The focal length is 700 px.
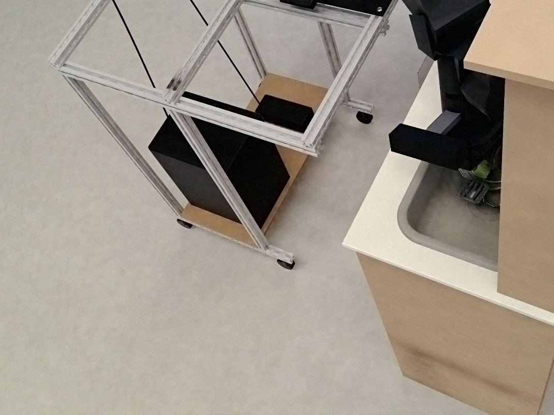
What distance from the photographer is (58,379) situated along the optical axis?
5.556 feet

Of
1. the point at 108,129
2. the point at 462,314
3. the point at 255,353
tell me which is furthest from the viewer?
the point at 255,353

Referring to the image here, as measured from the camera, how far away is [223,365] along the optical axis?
1.604m

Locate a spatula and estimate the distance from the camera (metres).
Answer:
(483,172), 0.936 metres

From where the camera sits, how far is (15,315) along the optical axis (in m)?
1.812

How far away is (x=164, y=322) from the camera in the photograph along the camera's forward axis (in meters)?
1.693

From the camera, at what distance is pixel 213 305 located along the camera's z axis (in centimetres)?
168.2

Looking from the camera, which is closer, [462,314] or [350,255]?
[462,314]

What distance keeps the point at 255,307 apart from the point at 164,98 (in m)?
0.665

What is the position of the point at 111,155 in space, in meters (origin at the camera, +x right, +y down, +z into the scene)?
(-0.465, -0.147, 1.985)

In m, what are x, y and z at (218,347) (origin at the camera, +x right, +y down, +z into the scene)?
(-0.135, 0.324, 1.627)

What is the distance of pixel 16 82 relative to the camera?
7.307 ft

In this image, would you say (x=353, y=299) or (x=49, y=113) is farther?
(x=49, y=113)

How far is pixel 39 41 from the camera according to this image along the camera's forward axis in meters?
2.292

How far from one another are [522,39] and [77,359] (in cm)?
148.0

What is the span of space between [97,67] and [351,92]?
31.99 inches

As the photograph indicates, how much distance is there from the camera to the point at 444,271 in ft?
2.816

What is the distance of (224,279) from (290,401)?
346 millimetres
